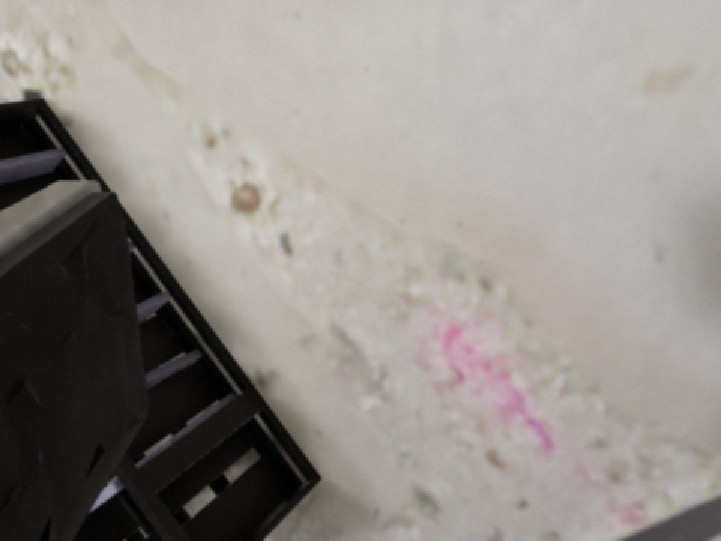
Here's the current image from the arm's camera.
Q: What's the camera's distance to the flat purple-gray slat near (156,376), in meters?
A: About 0.207 m.
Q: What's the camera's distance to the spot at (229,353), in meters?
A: About 0.223 m.
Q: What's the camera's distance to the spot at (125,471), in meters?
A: About 0.182 m.
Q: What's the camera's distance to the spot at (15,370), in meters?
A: About 0.057 m.
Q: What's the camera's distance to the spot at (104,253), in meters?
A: About 0.072 m.
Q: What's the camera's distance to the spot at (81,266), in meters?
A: About 0.067 m.
